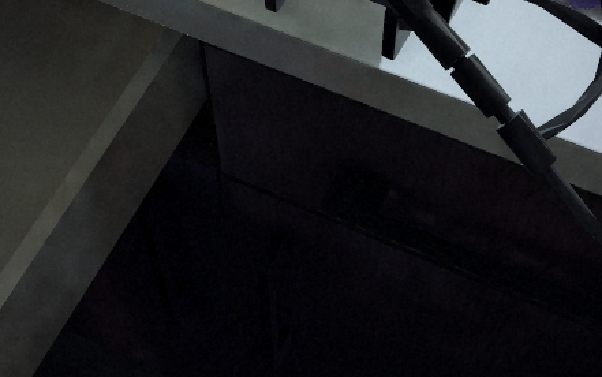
| depth reading for the surface at x=511, y=373 | 0.864m |
| distance from camera to the surface at x=513, y=223 | 0.686m |
| further back: the surface at x=501, y=115 or the surface at x=71, y=52 | the surface at x=71, y=52 |
| lens-to-surface at x=406, y=26 distance | 0.544m |
| 3D distance between the surface at x=406, y=26 and the surface at x=513, y=223 | 0.191m |
| the surface at x=96, y=245 camera distance | 0.725m |
